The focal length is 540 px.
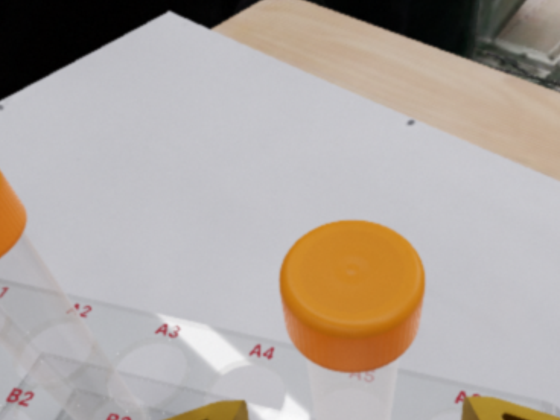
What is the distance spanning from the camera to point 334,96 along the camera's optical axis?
31.7 centimetres

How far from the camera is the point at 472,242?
0.233 meters

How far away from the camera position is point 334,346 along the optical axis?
71 mm

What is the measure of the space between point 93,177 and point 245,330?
0.411ft

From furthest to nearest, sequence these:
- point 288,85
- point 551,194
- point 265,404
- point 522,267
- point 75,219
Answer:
1. point 288,85
2. point 75,219
3. point 551,194
4. point 522,267
5. point 265,404

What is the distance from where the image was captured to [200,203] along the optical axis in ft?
0.883

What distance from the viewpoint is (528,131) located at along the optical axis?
0.312m

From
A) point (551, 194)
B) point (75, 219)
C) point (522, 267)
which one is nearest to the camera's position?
point (522, 267)

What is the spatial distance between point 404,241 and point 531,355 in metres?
0.147

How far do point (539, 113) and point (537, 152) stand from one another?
3.8 centimetres

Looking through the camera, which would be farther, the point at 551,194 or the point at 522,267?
the point at 551,194

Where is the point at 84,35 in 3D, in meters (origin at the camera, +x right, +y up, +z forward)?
(-0.366, 0.328, 1.132)

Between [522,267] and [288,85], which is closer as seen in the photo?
[522,267]

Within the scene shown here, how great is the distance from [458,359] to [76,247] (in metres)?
0.174

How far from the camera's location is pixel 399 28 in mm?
1589

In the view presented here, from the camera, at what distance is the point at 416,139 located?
0.284 meters

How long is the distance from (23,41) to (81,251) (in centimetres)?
95.3

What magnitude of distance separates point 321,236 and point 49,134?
274 millimetres

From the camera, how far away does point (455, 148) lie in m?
0.276

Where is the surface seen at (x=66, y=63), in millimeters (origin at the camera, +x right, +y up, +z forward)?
(-403, 277, 1139)

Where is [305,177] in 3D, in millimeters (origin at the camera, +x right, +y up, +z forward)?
(13, 16, 274)

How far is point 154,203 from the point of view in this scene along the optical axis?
27.3cm

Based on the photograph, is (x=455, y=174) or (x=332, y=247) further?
(x=455, y=174)
